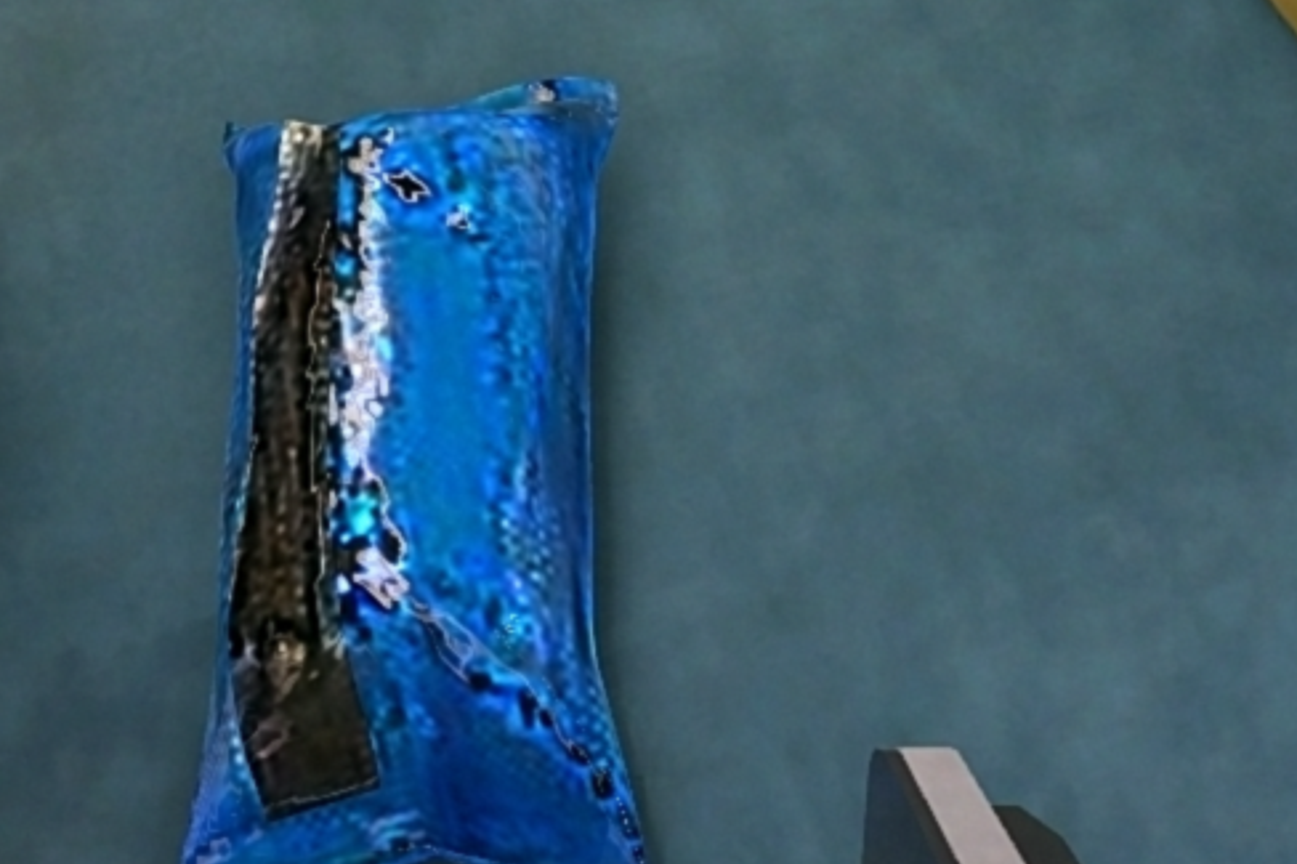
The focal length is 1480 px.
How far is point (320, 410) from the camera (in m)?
0.186
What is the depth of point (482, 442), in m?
0.186
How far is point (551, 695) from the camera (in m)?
0.181
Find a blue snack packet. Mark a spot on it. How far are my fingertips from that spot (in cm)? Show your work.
Where the fingertips would meet: pixel (426, 813), depth ≈ 14.1 cm
Blue snack packet: pixel (328, 732), depth ≈ 18.3 cm
Ahead = object depth − fingertip depth = 18.3 − 14.1 = 4.2 cm
Right of the fingertips ≈ -1.4 cm
Down from the fingertips ≈ 0.2 cm
Straight-line distance = √(ahead² + right² + down²) = √(4.2² + (-1.4)² + 0.2²) = 4.4 cm
